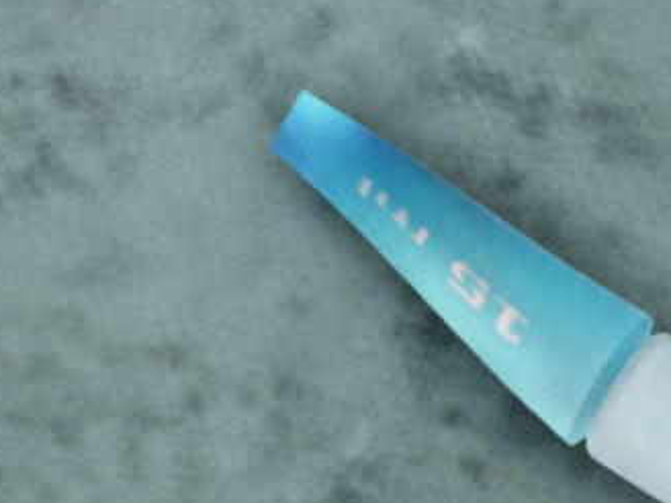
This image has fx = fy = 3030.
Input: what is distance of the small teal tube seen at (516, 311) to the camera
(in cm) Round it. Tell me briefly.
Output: 34cm.
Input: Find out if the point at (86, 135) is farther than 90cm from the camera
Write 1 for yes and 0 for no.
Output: 0
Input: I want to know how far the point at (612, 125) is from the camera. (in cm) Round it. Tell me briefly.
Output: Close to 37cm.
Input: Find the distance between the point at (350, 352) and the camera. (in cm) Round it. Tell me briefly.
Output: Approximately 36cm.
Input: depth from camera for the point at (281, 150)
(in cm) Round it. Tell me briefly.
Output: 36cm.
